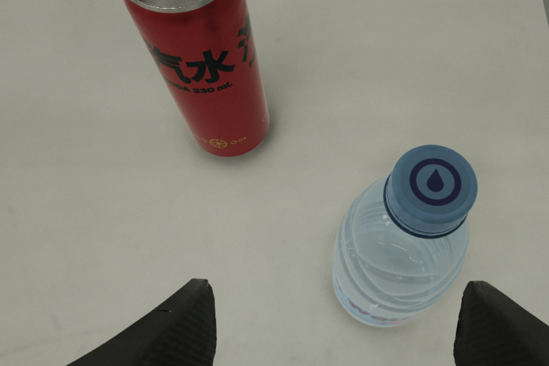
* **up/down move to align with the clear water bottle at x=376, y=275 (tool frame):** 3.3 centimeters down
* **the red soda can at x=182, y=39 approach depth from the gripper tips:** 13.6 centimeters
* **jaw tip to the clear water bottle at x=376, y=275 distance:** 8.7 centimeters
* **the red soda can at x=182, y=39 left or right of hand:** left
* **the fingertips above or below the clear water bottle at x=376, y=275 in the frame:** below
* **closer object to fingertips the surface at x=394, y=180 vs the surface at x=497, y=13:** the surface at x=394, y=180
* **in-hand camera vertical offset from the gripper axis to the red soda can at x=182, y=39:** 6.1 centimeters up
